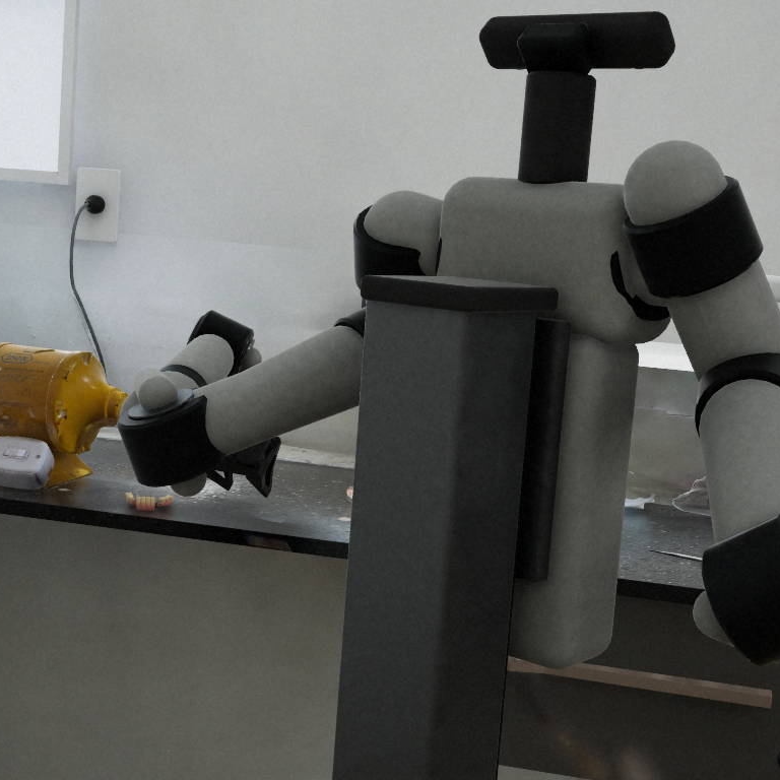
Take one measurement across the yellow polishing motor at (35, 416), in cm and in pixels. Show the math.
Physical size ≈ 19.4 cm
Edges: (27, 489), (43, 348)
Size in the image = √((43 - 27)² + (489 - 348)²) = 142 px
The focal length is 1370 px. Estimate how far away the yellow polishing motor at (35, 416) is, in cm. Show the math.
Distance from the camera = focal length × physical size / size in the image = 1370 × 19.4 / 142 = 187.2 cm
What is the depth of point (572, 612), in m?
1.152
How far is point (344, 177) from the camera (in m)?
2.092
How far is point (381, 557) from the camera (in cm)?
108.9
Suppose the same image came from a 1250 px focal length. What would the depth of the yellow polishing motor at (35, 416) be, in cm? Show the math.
Distance from the camera = focal length × physical size / size in the image = 1250 × 19.4 / 142 = 170.8 cm
